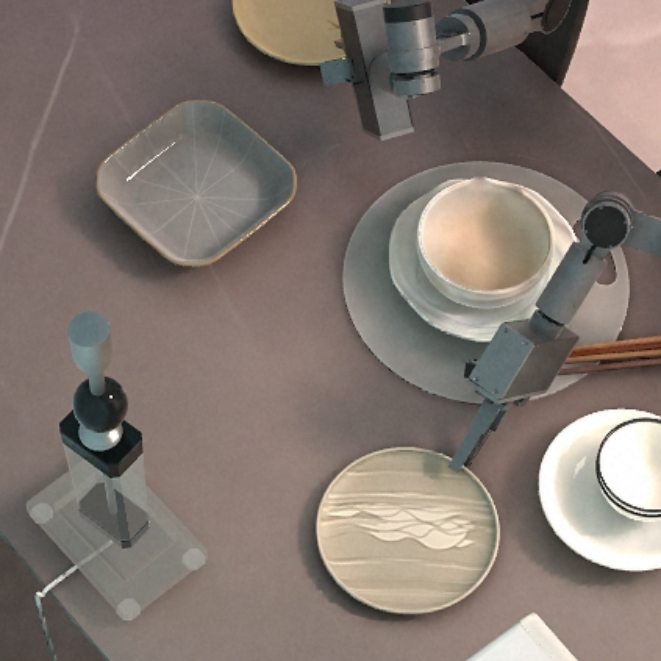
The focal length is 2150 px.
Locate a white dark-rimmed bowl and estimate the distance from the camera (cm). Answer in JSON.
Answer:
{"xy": [650, 466], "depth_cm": 239.4}

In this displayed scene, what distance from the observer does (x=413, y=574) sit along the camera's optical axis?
2.347m

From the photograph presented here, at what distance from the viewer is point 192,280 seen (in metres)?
2.546

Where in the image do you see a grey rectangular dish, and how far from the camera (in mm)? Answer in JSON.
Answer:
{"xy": [171, 182], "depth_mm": 2609}

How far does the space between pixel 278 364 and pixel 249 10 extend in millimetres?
516

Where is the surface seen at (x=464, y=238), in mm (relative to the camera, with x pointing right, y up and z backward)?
(159, 109, -2547)

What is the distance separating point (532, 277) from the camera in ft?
8.025

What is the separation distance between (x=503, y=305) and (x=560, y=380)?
0.109 meters

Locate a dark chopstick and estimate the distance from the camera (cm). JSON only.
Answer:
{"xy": [597, 369], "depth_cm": 248.1}

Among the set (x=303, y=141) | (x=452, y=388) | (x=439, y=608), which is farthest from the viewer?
(x=303, y=141)

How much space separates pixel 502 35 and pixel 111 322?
1.838ft

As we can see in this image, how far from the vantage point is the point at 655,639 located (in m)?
2.321

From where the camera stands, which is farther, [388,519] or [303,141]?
[303,141]

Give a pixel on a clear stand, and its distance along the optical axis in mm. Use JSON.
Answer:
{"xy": [103, 514], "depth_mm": 2266}

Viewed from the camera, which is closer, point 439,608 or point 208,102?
point 439,608

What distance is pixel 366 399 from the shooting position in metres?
2.467

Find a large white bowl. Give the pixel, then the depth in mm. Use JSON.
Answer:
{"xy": [491, 247], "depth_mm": 2546}

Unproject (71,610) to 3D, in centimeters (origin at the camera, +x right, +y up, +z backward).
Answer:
(-28.1, -30.3, -232.7)

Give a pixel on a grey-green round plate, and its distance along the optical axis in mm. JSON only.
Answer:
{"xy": [441, 553], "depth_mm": 2360}

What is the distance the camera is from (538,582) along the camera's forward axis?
2.353m

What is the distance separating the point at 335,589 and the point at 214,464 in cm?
20.4

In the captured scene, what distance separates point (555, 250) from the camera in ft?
8.331

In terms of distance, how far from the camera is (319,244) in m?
2.575
